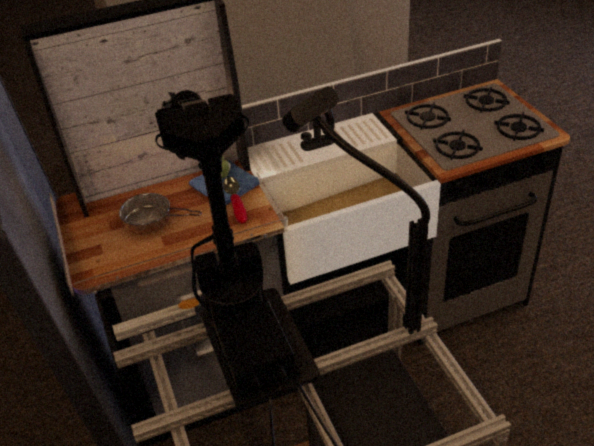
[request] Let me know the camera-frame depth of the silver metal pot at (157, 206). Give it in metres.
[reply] about 1.38 m
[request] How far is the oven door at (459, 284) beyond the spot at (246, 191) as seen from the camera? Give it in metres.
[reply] about 0.26 m
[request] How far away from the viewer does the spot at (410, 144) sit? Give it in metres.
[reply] about 1.48 m
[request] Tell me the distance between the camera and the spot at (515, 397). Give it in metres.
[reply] about 1.61 m
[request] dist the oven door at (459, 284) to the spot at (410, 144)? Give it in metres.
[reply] about 0.38 m
